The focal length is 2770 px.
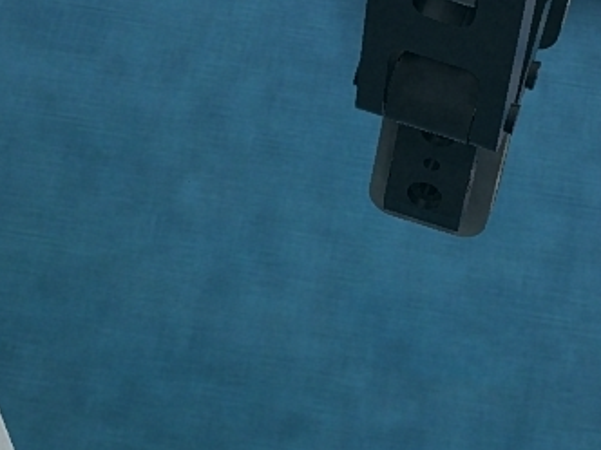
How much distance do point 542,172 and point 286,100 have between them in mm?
76

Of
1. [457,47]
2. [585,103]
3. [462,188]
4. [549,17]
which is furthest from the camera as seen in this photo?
[585,103]

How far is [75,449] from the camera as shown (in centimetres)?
68.8

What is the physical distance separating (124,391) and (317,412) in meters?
0.049

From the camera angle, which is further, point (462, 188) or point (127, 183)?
point (127, 183)

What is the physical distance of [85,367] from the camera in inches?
27.86

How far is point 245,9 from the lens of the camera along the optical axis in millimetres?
814

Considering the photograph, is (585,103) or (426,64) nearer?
(426,64)

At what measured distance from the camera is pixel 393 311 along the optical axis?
0.731 metres

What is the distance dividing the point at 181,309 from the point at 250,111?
81 millimetres

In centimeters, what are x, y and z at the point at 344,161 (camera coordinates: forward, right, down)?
(77.1, 1.2, -1.8)

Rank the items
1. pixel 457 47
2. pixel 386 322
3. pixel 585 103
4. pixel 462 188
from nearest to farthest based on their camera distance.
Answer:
1. pixel 457 47
2. pixel 462 188
3. pixel 386 322
4. pixel 585 103

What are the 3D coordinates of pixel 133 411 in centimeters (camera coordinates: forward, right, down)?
(69.8, -4.2, 4.7)

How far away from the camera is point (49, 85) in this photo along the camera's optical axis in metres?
0.783

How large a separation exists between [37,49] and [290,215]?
0.314ft

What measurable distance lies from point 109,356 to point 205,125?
0.093 metres

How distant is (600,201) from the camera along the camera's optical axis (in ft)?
2.518

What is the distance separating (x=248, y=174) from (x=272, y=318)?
55mm

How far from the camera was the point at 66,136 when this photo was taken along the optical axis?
769 millimetres

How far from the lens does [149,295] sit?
2.388 feet

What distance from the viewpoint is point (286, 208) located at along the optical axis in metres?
0.755

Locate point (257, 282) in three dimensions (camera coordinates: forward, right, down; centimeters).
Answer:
(73.4, -1.1, 1.5)

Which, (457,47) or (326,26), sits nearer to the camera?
(457,47)
